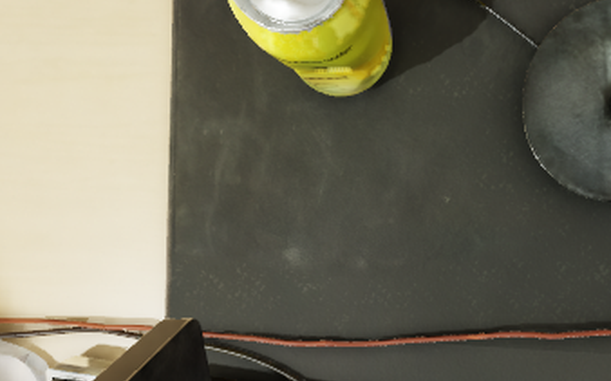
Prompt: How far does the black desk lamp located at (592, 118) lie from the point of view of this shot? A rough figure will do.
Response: That's 29 cm.

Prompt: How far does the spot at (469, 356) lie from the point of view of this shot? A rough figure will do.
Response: That's 32 cm.

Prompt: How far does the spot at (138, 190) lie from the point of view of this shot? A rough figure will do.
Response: That's 39 cm.

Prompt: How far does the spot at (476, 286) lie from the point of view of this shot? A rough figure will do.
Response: That's 32 cm.

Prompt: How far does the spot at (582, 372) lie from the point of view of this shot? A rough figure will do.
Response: That's 30 cm.

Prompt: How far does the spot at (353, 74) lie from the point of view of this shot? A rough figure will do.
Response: That's 29 cm.

